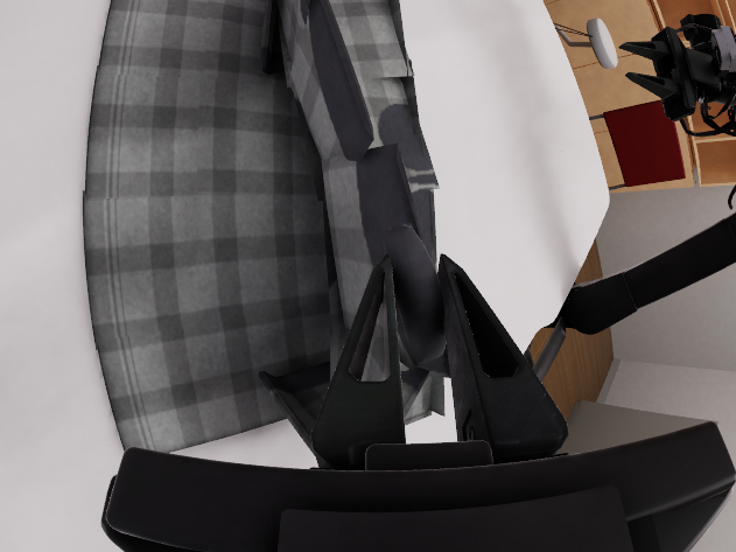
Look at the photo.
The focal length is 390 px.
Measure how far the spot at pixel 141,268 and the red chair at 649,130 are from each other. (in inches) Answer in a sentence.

The spot at pixel 141,268 and the red chair at 649,130 sit about 67.7 inches from each other.

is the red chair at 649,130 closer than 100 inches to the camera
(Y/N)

Y

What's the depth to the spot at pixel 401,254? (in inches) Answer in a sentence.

The estimated depth of the spot at pixel 401,254 from the camera is 4.4 inches.

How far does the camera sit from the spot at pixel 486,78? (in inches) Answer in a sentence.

From the viewpoint of this photo, the spot at pixel 486,78 is 15.6 inches away.

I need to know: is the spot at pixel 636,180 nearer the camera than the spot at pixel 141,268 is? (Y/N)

N

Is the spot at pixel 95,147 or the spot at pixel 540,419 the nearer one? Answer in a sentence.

Of the spot at pixel 95,147 and the spot at pixel 540,419, the one in front from the camera's view is the spot at pixel 540,419.

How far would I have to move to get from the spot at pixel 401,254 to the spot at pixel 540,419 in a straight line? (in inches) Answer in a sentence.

The spot at pixel 540,419 lies at a distance from the spot at pixel 401,254 of about 2.4 inches.

